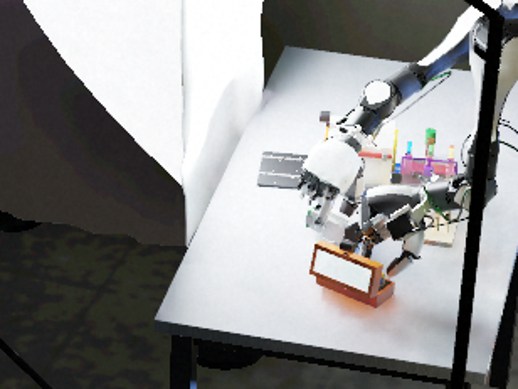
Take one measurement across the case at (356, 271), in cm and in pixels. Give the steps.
Actual span ≈ 16.0 cm
Edges: (313, 254), (395, 287)
Span in the image = √((395 − 313)² + (287 − 254)²) = 88 px
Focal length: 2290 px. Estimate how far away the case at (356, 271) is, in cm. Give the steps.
Depth = focal length × actual span ÷ span in the image = 2290 × 16.0 ÷ 88 = 416.4 cm
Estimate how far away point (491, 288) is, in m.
4.189
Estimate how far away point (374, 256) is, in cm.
427.2
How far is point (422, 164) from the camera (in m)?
4.530
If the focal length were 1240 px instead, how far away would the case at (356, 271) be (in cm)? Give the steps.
Depth = focal length × actual span ÷ span in the image = 1240 × 16.0 ÷ 88 = 225.5 cm
